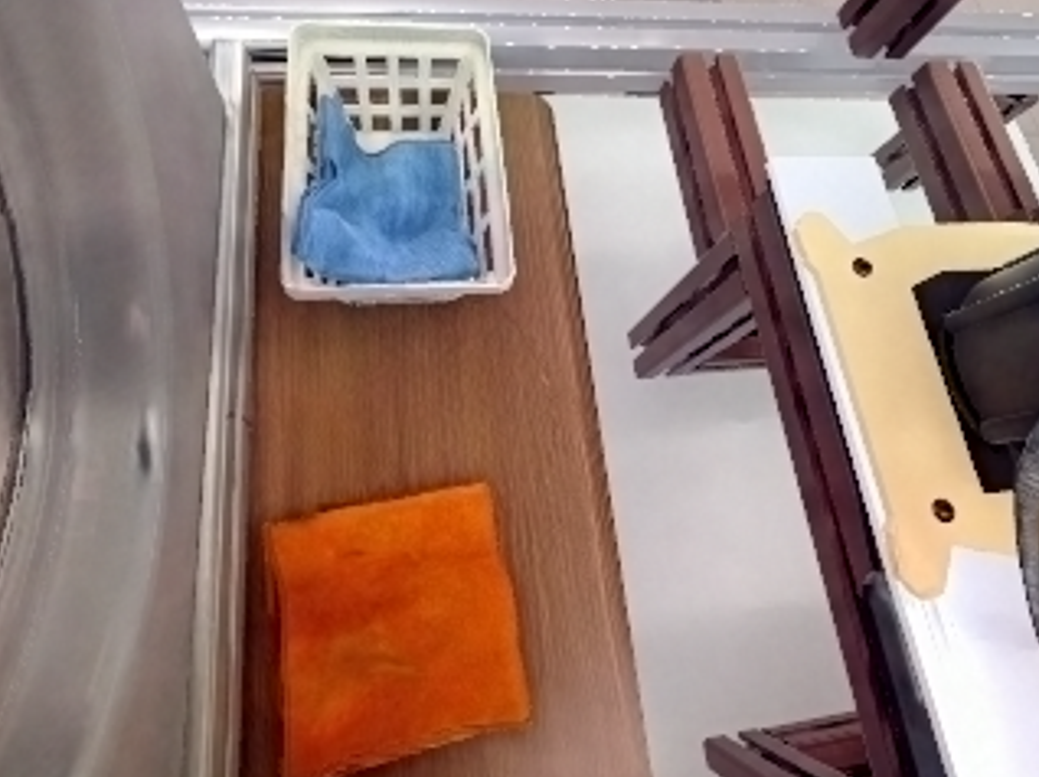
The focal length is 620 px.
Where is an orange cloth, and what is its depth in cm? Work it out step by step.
Pixel: (367, 612)
Edge pixels: (271, 660), (515, 610)
Size in pixels = √((515 - 271)² + (660 - 610)²) = 249 px
Real size ≈ 10.4 cm
Distance from the camera = focal length × real size / size in pixels = 620 × 10.4 / 249 = 25.9 cm
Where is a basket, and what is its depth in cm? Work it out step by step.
Pixel: (351, 37)
Edge pixels: (284, 163), (503, 163)
Size in pixels = 503 - 284 = 219 px
Real size ≈ 10.2 cm
Distance from the camera = focal length × real size / size in pixels = 620 × 10.2 / 219 = 28.9 cm
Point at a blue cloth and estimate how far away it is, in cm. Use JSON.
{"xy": [406, 190], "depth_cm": 33.3}
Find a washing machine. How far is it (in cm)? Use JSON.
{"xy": [96, 63], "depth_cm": 18.5}
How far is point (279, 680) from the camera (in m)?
0.256
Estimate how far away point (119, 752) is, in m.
0.169
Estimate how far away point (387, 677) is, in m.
0.254
